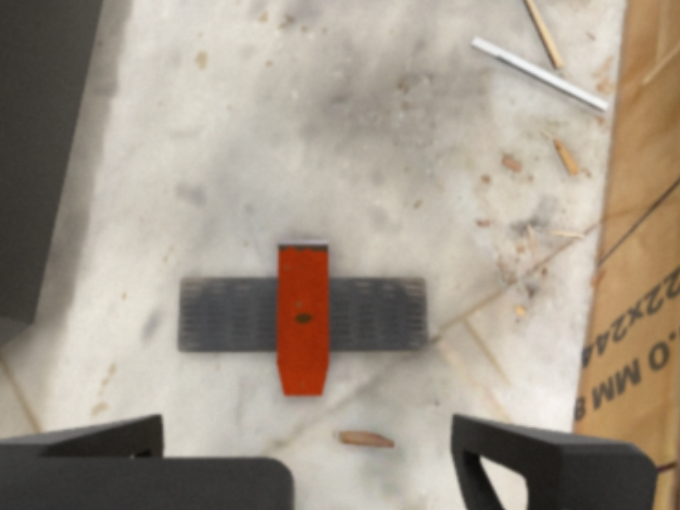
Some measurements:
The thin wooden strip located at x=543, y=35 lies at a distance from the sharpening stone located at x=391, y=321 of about 9.8 inches.
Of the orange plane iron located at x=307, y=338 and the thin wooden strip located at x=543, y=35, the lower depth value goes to the orange plane iron.
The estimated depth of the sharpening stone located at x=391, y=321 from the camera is 14.4 inches.
